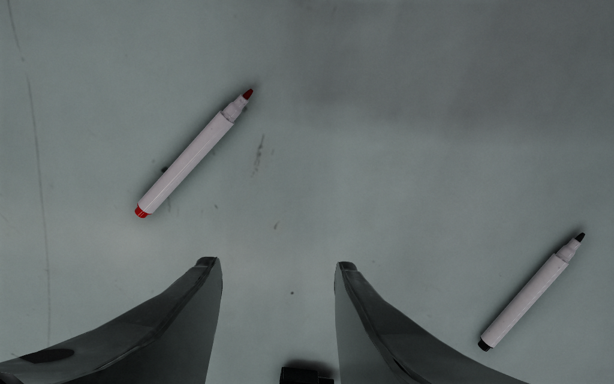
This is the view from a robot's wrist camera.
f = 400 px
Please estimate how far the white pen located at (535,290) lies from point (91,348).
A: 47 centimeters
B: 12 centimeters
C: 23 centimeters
C: 23 centimeters
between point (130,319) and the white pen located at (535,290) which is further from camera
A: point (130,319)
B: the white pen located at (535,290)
B: the white pen located at (535,290)
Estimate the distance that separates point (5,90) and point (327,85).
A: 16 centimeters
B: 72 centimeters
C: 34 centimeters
A: 16 centimeters
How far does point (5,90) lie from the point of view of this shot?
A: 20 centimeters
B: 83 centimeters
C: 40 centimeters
A: 20 centimeters
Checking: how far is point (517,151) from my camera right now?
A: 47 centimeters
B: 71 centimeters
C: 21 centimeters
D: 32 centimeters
C: 21 centimeters
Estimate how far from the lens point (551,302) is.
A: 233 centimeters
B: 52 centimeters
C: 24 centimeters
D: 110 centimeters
C: 24 centimeters
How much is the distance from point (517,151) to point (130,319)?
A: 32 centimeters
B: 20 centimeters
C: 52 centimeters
B: 20 centimeters
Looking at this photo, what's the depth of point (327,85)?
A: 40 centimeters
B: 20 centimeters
B: 20 centimeters
